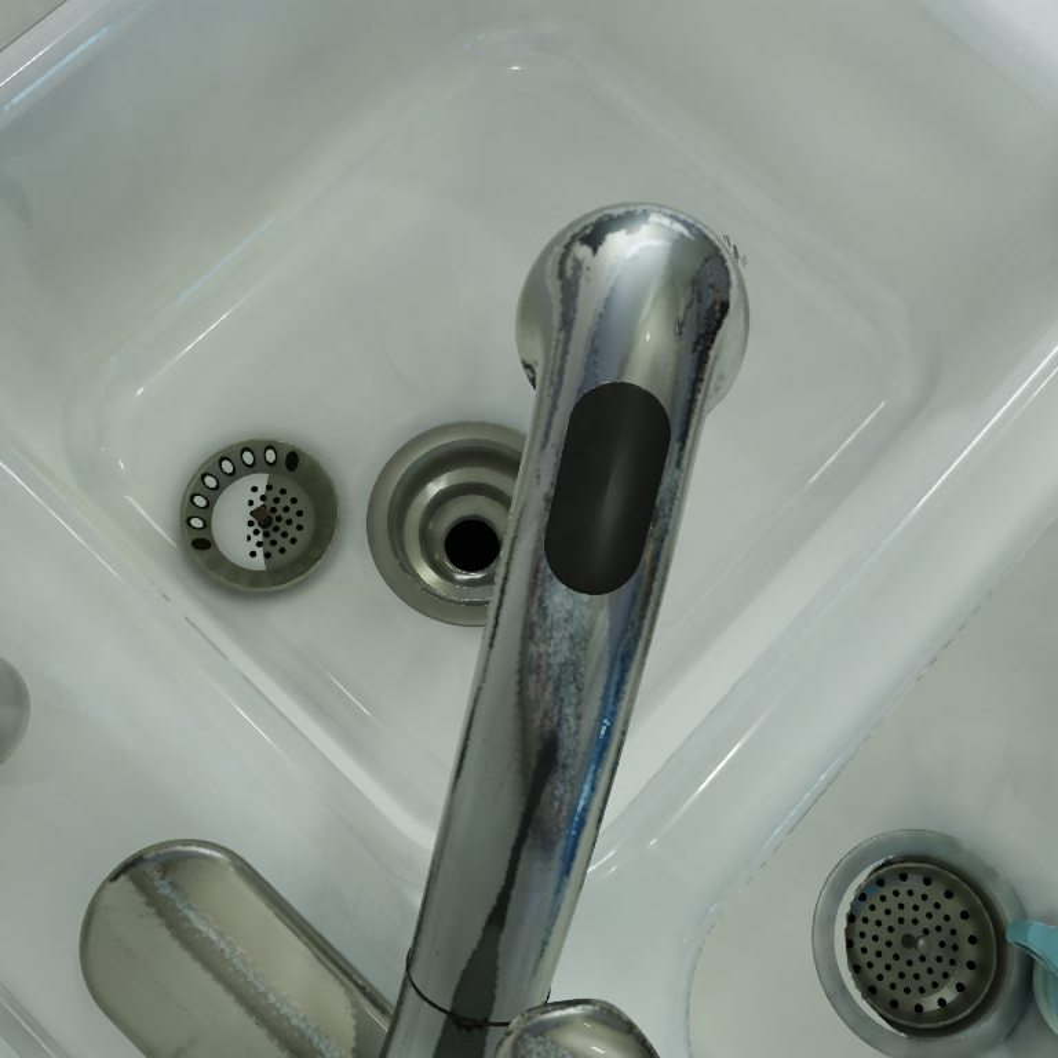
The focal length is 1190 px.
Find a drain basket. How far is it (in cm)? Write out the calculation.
Location: (296, 529)
Endpoints: (179, 515), (340, 515)
Apparent span = 340 − 179 = 161 px
True span ≈ 8.4 cm
Distance = focal length × true span ÷ apparent span = 1190 × 8.4 ÷ 161 = 62.1 cm
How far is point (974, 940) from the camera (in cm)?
62.9
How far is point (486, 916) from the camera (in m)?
0.232
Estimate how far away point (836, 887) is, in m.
0.614
